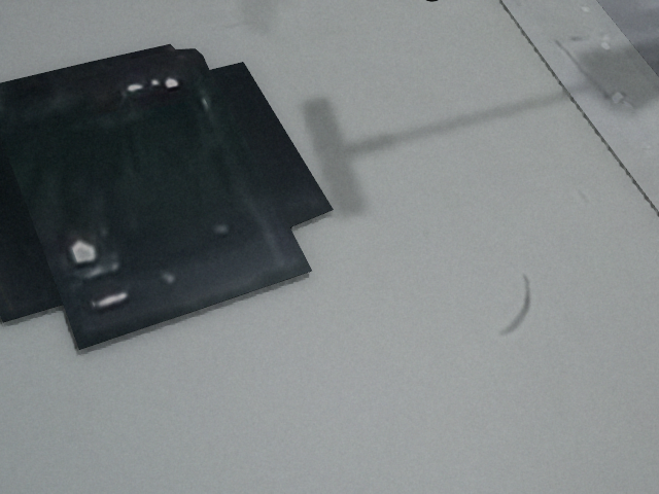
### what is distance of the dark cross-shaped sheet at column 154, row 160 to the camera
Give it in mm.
494

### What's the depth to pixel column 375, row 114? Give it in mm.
532

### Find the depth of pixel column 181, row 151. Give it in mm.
499

